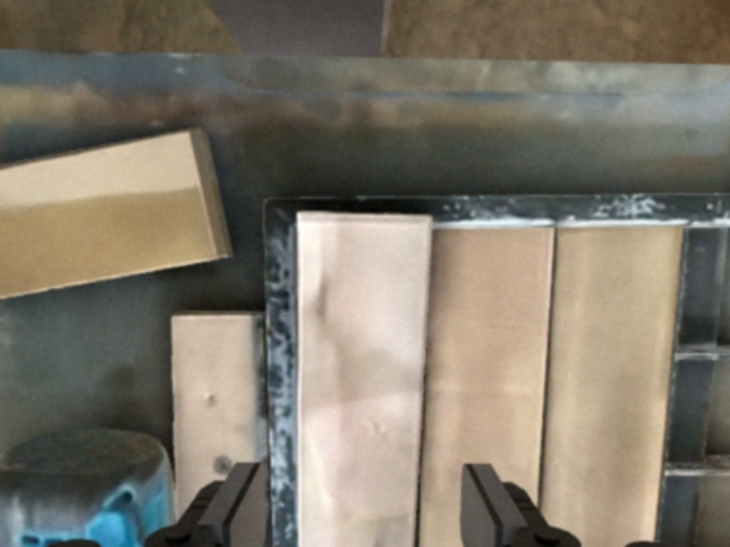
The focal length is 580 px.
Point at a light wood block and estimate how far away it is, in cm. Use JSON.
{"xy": [357, 315], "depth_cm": 20.6}
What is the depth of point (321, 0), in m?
0.430
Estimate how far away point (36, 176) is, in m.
0.215
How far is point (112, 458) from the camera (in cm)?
20.1
